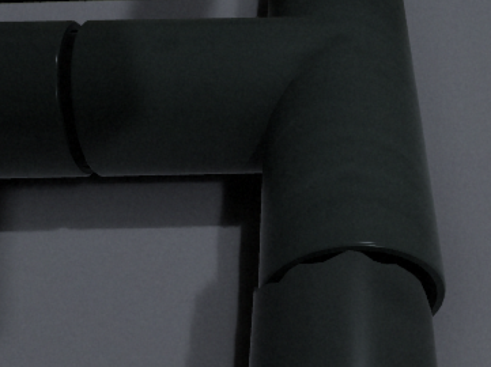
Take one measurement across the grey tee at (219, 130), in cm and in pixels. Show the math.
Actual size ≈ 6.7 cm
Opposite edges: (73, 153), (418, 101)
Size in pixels = √((418 - 73)² + (153 - 101)²) = 349 px
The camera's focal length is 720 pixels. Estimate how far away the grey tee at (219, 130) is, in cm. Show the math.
Depth = focal length · actual size / size in pixels = 720 · 6.7 / 349 = 13.8 cm
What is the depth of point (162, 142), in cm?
13.8
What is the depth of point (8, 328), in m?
0.137
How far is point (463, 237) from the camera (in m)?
0.149
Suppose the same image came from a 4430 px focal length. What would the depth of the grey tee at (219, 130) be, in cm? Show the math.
Depth = focal length · actual size / size in pixels = 4430 · 6.7 / 349 = 85.0 cm
